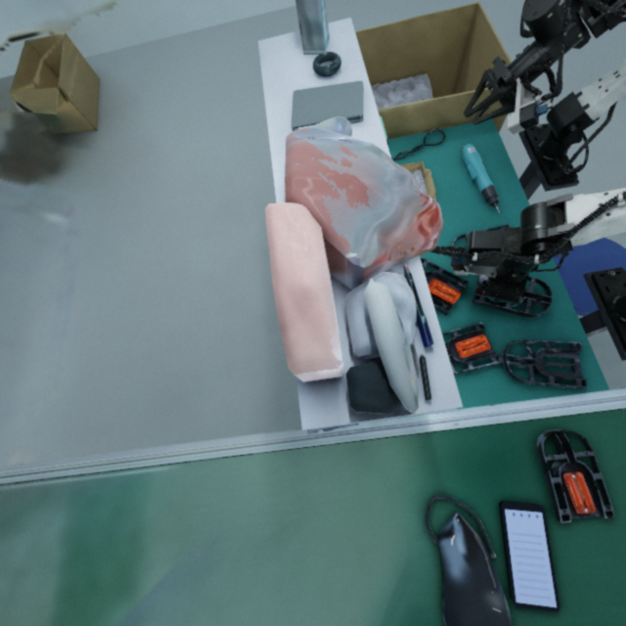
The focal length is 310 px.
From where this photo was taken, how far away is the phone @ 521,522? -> I'd say 61.5 centimeters.
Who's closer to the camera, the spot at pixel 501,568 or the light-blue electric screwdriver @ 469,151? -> the spot at pixel 501,568
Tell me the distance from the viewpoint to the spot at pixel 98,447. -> The depth is 165.4 centimeters.
